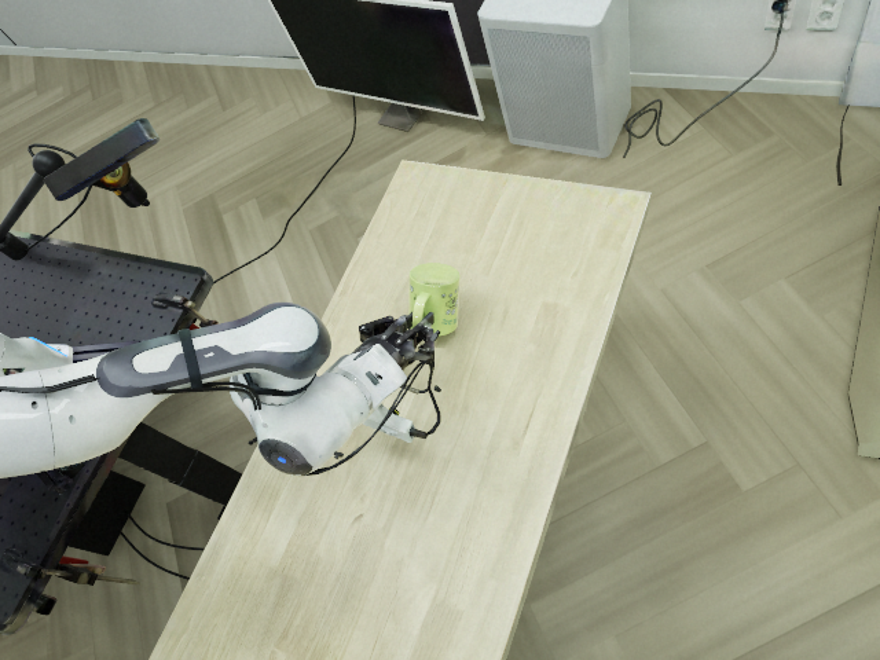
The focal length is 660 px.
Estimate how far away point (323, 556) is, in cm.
101.8
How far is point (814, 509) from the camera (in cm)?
148.2
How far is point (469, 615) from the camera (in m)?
0.920
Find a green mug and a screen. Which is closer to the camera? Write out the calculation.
Green mug: at (432, 289), depth ≈ 105.2 cm
Screen: at (377, 65), depth ≈ 215.6 cm
Comparison: 105.2 < 215.6
Closer: green mug
